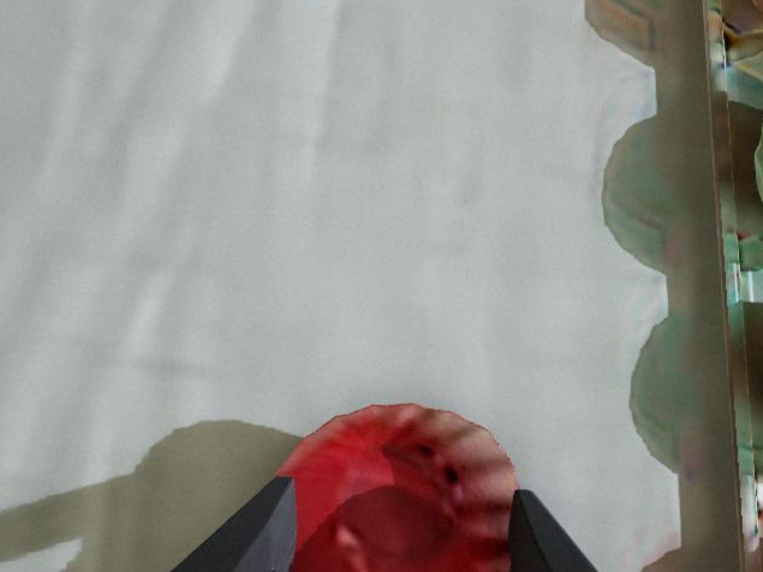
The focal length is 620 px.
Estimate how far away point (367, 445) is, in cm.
12.2
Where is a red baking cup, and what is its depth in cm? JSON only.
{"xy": [445, 475], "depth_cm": 12.6}
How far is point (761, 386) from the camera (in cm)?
14.2
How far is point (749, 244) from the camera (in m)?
0.146
